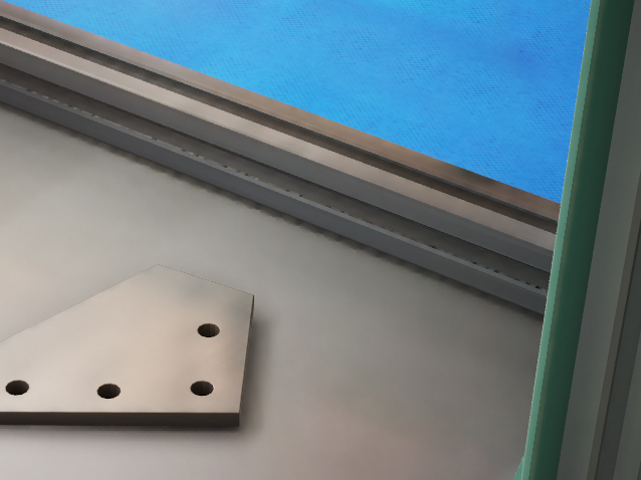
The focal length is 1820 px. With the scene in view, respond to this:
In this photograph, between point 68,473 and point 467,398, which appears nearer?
point 68,473

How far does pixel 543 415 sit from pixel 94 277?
246mm

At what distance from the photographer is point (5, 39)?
0.50 metres

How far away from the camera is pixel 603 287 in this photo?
214 millimetres

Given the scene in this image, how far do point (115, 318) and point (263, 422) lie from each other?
0.05m

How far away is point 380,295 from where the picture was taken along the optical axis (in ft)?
1.47

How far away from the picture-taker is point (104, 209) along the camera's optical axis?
475 mm

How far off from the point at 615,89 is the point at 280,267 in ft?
0.86

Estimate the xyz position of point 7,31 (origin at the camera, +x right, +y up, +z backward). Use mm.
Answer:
(-86, 57, -503)

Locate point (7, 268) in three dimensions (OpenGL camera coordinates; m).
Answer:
(-0.078, -0.007, -0.452)

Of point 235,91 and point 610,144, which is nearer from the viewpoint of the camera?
point 610,144

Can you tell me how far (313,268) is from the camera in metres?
0.46

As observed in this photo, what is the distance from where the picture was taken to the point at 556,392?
22.0 centimetres

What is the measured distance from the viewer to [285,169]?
0.46m

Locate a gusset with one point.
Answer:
(144, 324)

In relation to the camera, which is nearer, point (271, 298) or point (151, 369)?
point (151, 369)

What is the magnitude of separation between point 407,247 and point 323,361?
0.140ft

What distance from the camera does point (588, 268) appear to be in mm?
213
